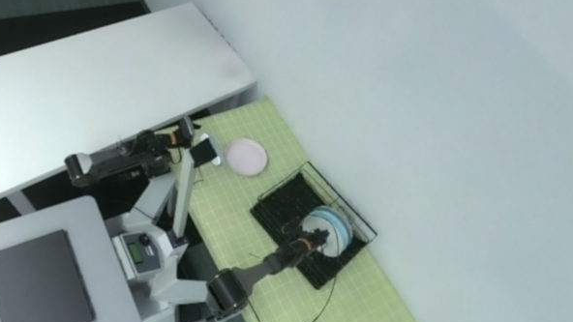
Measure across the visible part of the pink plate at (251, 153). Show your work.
Real size ≈ 18.2 cm
Edges: (230, 142), (260, 171)
Size in the image = √((260 − 230)² + (171 − 142)²) = 42 px
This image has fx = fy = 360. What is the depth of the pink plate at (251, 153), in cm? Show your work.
Distance from the camera = focal length × real size / size in the image = 360 × 18.2 / 42 = 156.0 cm
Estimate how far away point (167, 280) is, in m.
1.339
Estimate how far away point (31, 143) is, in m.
1.390
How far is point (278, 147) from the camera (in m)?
1.640
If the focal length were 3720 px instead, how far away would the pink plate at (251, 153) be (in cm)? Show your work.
Distance from the camera = focal length × real size / size in the image = 3720 × 18.2 / 42 = 1612.0 cm
